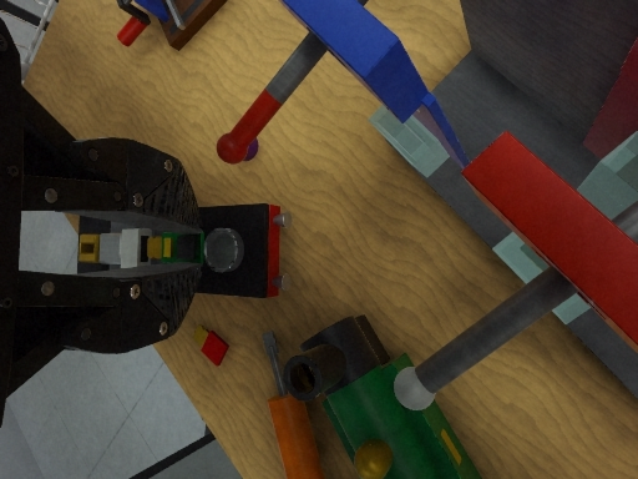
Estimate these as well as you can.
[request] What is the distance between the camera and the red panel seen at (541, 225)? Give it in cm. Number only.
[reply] 5.0
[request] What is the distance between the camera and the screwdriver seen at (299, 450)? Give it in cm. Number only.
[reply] 20.4
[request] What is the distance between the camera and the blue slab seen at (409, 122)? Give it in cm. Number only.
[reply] 13.0
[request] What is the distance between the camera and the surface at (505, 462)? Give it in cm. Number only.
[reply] 17.4
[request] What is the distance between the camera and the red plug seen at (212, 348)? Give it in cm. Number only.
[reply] 25.2
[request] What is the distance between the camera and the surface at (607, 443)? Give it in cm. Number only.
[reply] 15.8
